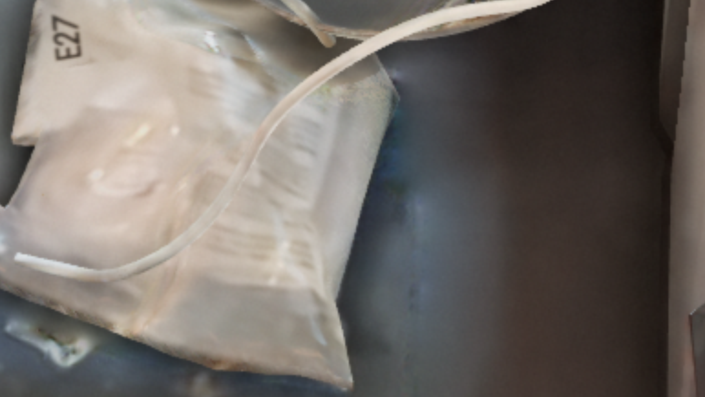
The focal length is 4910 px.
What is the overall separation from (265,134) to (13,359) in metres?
0.089

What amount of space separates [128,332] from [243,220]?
0.037 m

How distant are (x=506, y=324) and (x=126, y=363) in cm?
8.7

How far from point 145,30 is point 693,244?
15.8 centimetres

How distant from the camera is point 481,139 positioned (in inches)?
45.47

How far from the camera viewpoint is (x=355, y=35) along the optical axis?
1113 millimetres

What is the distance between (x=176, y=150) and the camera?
1.117 meters

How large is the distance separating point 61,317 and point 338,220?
6.7 cm

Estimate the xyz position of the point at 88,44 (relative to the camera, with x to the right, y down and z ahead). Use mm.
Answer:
(-61, -36, 1144)

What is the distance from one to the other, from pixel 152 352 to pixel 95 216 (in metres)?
0.033

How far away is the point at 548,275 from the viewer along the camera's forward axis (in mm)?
1130

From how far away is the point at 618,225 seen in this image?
113.9cm

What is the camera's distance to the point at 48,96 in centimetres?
113.7

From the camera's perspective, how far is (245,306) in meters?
1.106

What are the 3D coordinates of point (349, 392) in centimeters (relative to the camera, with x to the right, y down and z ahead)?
(-0.1, 4.4, 111.1)

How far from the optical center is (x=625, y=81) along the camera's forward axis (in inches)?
45.87

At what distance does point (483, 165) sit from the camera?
3.774 feet

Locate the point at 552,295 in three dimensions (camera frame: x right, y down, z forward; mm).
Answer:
(46, 22, 1126)
